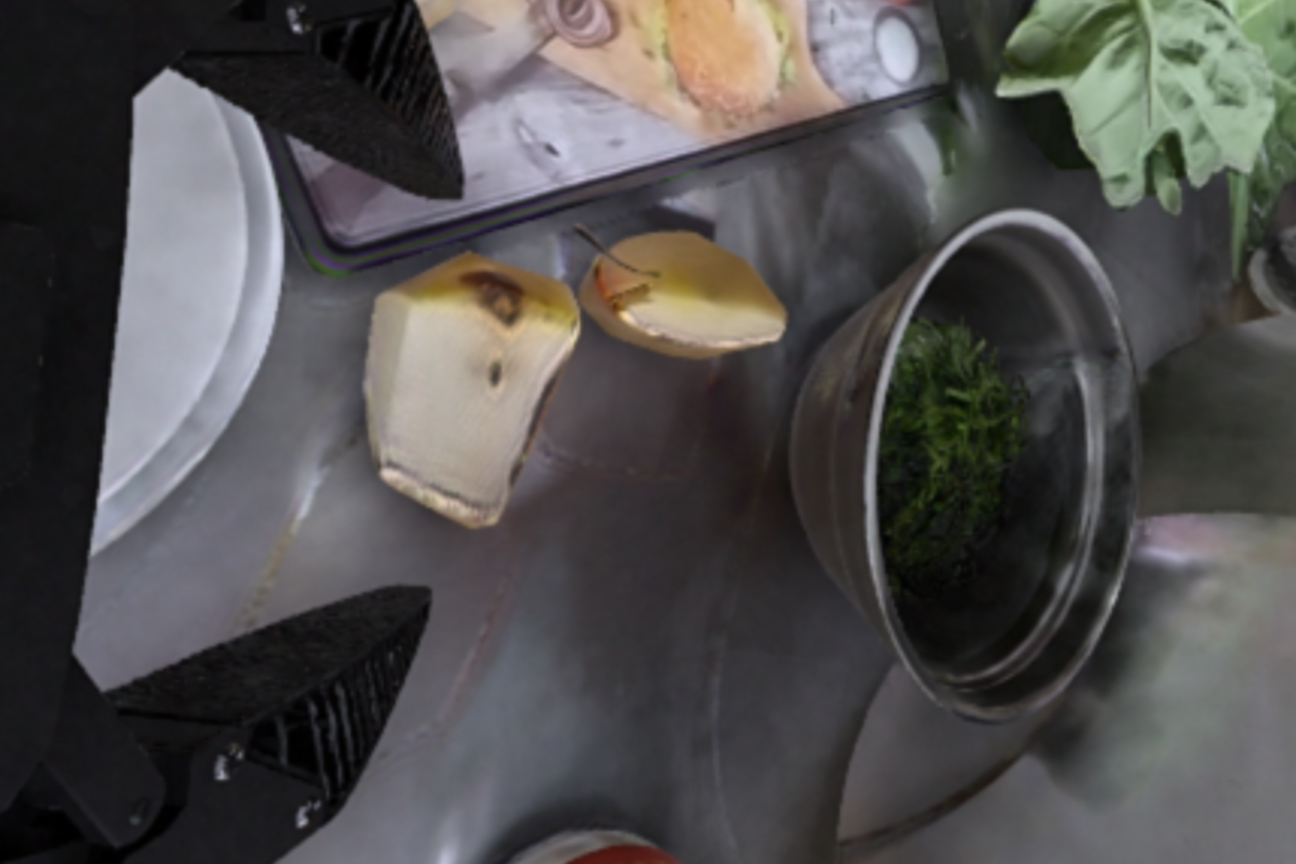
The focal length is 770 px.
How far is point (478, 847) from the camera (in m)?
0.235
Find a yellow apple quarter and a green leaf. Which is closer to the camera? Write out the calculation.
Yellow apple quarter: pixel (726, 306), depth: about 25.3 cm
Green leaf: pixel (1143, 28), depth: about 32.6 cm
Depths: 25.3 < 32.6
Answer: yellow apple quarter
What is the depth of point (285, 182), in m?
0.201
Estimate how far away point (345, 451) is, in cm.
21.4
